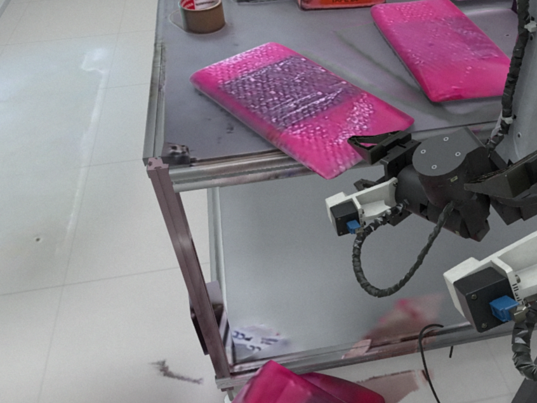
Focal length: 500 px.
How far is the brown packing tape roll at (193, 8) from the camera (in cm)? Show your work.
Physical size: about 8.8 cm
Edge pixels: (181, 17), (223, 10)
Size in pixels = sqrt((223 - 181)^2 + (17 - 10)^2) = 43 px
Depth = focal length * physical size / size in pixels = 500 * 8.8 / 43 = 102.3 cm
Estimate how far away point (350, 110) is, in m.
0.775
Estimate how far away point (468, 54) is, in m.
0.891
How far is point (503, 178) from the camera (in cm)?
35.8
